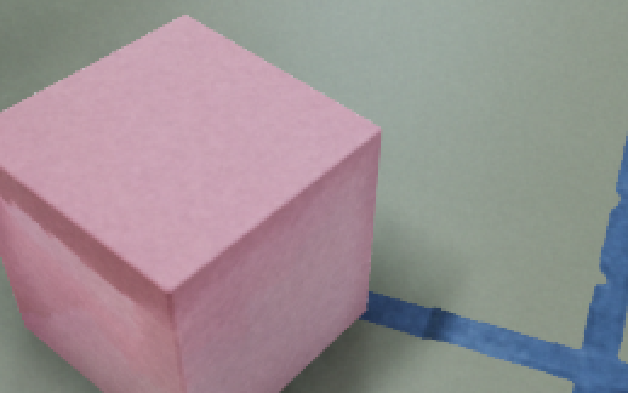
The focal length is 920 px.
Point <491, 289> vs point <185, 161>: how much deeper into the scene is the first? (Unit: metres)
Point <491, 289> is 0.057 m farther back.

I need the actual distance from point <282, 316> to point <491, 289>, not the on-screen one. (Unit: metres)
It comes to 0.067 m.

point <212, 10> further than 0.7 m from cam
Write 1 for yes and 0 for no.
0

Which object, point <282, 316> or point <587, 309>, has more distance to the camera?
Point <587, 309> is deeper.

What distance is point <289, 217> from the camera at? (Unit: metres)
0.177 m or so.

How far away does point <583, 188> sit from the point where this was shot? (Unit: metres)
It's 0.265 m away.

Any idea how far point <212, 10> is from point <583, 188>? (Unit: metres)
roughly 0.143 m

